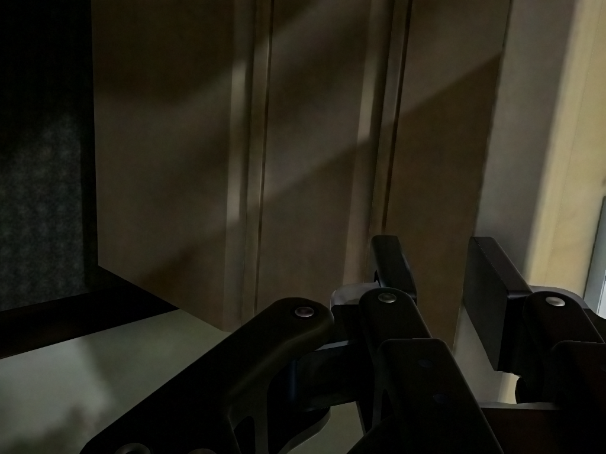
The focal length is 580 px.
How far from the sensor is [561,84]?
5.91 inches

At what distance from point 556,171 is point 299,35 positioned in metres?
0.355

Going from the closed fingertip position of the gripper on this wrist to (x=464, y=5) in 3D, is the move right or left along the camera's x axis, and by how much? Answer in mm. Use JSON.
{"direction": "right", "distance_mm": 69}

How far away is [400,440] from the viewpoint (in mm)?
87

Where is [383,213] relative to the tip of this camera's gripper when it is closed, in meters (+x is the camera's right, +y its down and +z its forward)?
(0.025, -0.022, 0.282)

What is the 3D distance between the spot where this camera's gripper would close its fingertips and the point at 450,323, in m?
0.275

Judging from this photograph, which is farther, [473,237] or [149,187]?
[149,187]

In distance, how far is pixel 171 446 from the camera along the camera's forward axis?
0.083 metres

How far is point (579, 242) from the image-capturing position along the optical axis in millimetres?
222

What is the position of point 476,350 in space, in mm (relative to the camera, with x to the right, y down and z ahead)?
(53, 38, 179)

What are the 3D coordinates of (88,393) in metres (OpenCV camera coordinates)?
(-0.232, 0.181, 0.629)

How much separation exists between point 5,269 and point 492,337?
76.1 cm

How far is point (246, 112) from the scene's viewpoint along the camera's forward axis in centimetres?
54.4

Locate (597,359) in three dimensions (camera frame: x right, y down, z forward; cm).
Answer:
(4.9, 2.2, 9.6)

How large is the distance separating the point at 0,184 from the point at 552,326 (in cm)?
75.8

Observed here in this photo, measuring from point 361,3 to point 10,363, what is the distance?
55.4cm

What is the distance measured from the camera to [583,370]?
0.306 feet

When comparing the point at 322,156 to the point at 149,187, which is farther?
the point at 149,187

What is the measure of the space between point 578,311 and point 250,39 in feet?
1.509

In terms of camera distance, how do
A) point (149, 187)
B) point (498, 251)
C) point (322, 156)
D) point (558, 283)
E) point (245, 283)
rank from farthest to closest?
point (149, 187), point (245, 283), point (322, 156), point (558, 283), point (498, 251)

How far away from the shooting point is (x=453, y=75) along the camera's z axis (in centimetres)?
39.5

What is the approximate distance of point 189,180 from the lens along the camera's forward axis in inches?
23.85

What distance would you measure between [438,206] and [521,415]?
335mm

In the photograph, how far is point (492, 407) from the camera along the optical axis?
0.096 metres

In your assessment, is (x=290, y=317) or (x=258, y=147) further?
(x=258, y=147)

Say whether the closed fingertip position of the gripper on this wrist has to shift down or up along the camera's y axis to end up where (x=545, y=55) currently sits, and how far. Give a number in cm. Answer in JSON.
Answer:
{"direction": "up", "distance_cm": 5.6}

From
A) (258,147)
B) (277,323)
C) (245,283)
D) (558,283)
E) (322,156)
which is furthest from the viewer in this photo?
(245,283)
